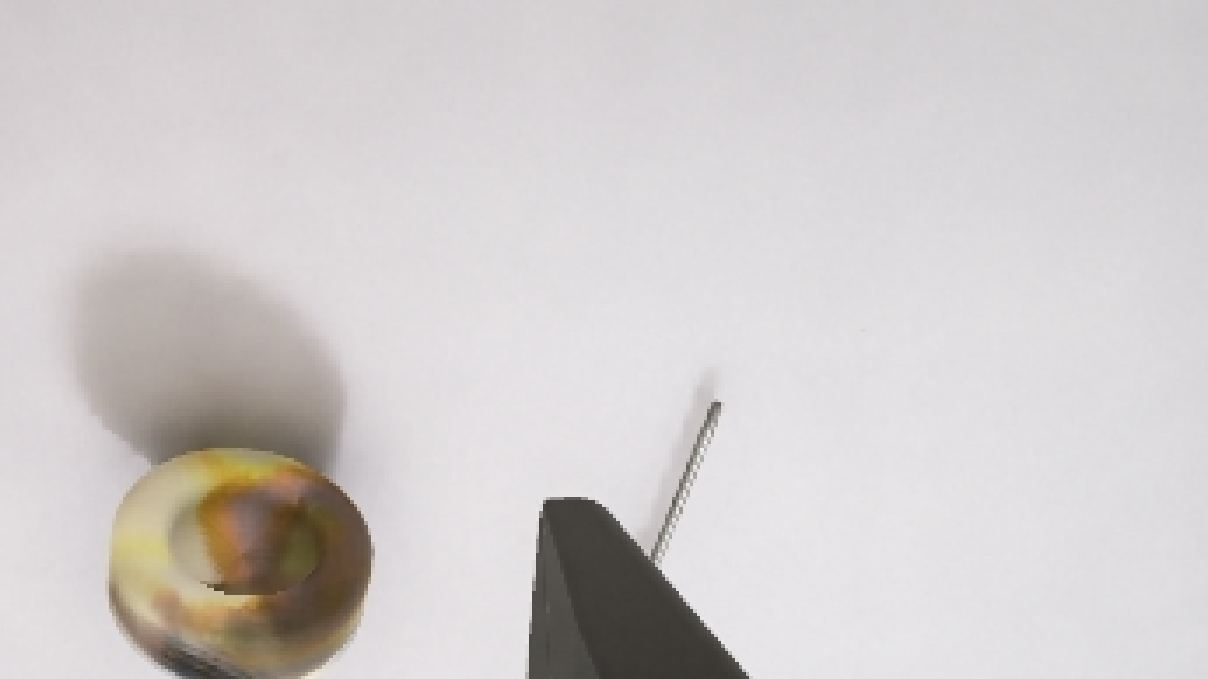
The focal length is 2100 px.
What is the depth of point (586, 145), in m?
0.129
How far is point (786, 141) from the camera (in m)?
0.128
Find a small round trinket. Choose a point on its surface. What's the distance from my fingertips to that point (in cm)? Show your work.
Where the fingertips would meet: pixel (171, 584), depth: about 11.4 cm
Small round trinket: pixel (208, 579), depth: about 14.2 cm
Ahead = object depth - fingertip depth = 14.2 - 11.4 = 2.8 cm
Right of the fingertips: about 0.0 cm
Down from the fingertips: about 0.1 cm
Straight-line distance = sqrt(ahead^2 + right^2 + down^2) = sqrt(2.8^2 + 0.0^2 + 0.1^2) = 2.8 cm
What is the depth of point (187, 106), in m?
0.129
